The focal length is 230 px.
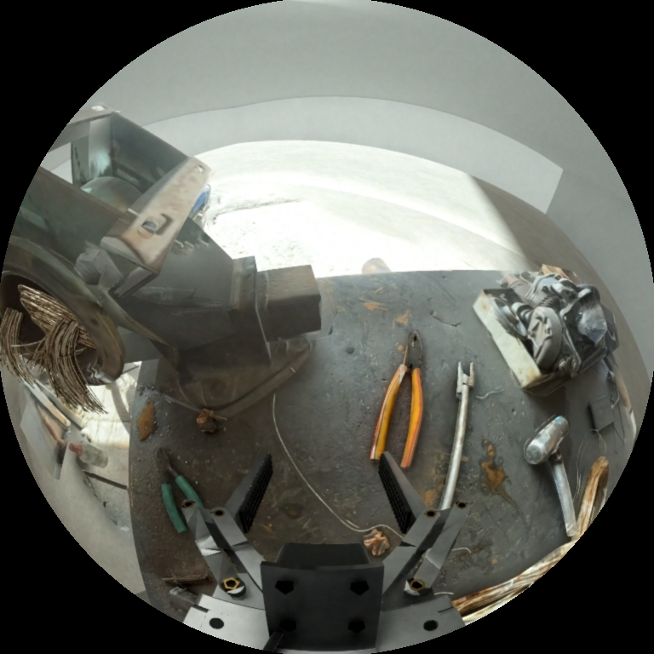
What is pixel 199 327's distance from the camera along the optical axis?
19.5 cm

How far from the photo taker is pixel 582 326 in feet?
0.756

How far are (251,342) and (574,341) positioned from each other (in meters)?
0.561

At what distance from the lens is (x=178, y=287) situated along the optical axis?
0.542ft

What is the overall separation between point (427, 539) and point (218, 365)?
11.21 inches

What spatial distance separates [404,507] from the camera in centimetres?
9.2

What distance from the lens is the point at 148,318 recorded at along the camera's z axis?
0.495ft

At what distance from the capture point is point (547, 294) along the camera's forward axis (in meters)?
0.303

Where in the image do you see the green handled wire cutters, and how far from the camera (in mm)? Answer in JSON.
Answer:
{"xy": [169, 504], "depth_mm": 171}

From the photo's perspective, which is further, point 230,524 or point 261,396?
point 261,396

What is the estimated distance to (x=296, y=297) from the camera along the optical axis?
0.245 m

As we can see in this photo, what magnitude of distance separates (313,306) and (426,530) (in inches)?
8.82

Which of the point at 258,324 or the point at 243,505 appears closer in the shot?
the point at 243,505

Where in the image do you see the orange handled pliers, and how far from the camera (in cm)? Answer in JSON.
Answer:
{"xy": [411, 350], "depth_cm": 33.9}

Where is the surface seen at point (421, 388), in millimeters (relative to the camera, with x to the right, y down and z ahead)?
(131, 86, 291)

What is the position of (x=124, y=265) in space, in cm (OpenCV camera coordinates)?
(-13.2, -4.0, 10.3)

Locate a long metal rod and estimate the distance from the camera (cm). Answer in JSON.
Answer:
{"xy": [456, 459], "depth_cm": 22.6}

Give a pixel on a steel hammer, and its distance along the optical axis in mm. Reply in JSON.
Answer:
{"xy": [547, 439], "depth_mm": 199}

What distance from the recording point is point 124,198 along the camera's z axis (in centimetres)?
14.6

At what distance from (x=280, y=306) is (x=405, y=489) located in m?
0.202

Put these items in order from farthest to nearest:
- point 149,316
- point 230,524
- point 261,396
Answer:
point 261,396, point 149,316, point 230,524
